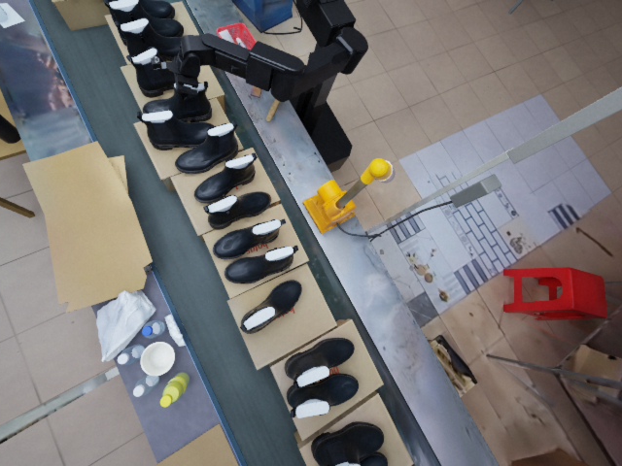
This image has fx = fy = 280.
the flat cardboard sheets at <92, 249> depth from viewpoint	93.8cm.
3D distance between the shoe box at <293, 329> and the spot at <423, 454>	75.6cm.
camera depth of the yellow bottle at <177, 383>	84.4cm.
